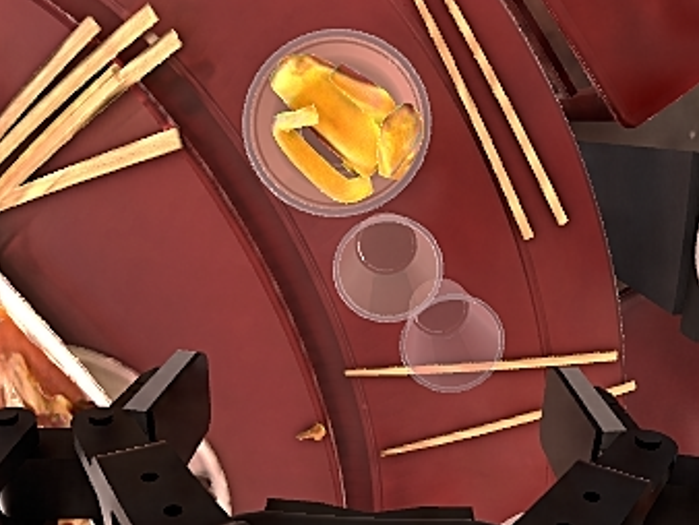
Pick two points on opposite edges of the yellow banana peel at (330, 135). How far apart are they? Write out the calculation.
Real size ≈ 8.0 cm
Edge pixels: (306, 177), (366, 77)
Size in pixels = √((366 - 306)² + (177 - 77)²) = 117 px
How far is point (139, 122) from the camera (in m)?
0.388
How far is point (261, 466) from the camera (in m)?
0.437
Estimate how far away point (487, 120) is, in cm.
42.9
